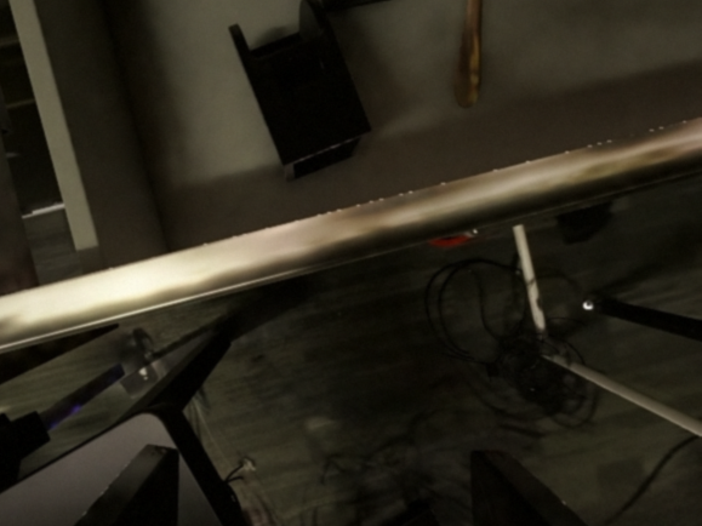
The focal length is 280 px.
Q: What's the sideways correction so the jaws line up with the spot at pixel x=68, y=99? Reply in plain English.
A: Something like 107 mm left.
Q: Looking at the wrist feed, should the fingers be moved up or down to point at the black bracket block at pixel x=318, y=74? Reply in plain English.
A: Nudge it up.
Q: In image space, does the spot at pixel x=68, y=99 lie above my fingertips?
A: Yes.
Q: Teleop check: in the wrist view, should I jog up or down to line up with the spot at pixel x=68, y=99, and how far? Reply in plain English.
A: You need 117 mm up.
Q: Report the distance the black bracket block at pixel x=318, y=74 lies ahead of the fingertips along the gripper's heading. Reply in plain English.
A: 83 mm forward.
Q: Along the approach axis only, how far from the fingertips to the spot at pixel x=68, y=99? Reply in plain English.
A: About 49 mm.
